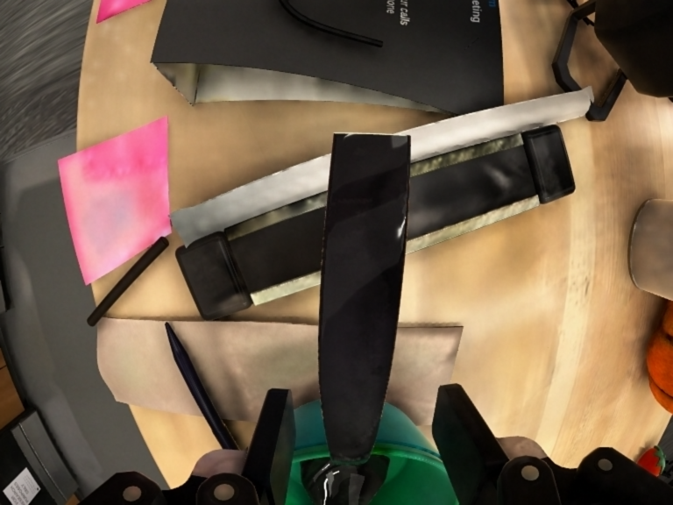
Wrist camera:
[request] The dark pencil seen at (97, 313): more than 10 in from the lens or not?
Options: No | Yes
[reply] No
[request] Does the gap between the lens and the black utensil seen at (367, 163) exceed 1.4 in?
Options: No | Yes
[reply] Yes
[request] Where along the depth axis is the long black bar seen at (468, 183), counting from the camera?
Options: 8.5 in | 13.1 in | 5.5 in | 3.6 in
[reply] 5.5 in
[request] Estimate the camera's range to the pink sticky note seen at (123, 215).
Options: 4.0 in | 5.9 in | 2.7 in | 1.8 in
[reply] 5.9 in
[request] Give me the range from the camera to point (582, 31).
Options: 3.3 in | 8.7 in | 5.3 in
[reply] 5.3 in
[request] From where this photo was taken, how far away is the dark pen seen at (191, 380)?
Options: 16.9 in | 10.2 in | 6.1 in | 28.1 in
[reply] 6.1 in
[request] What distance separates point (170, 482) from the camera?
Options: 7.3 in | 4.0 in
[reply] 7.3 in
[request] What is the direct line distance between the dark pen seen at (191, 380) and point (301, 205)?
Options: 4.6 in | 7.3 in | 2.9 in
[reply] 4.6 in
